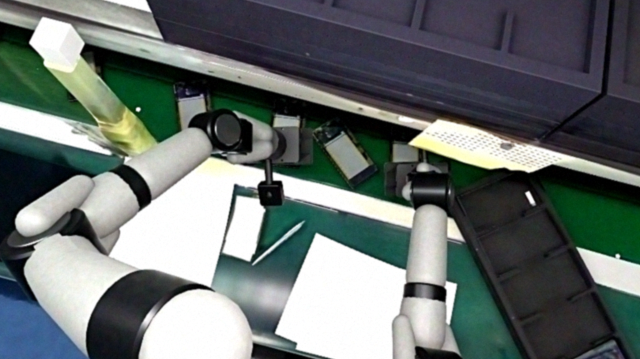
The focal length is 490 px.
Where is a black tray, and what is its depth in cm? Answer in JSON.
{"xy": [515, 264], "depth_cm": 101.5}
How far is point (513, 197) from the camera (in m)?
1.052
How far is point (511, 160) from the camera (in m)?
0.699
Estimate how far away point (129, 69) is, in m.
1.106
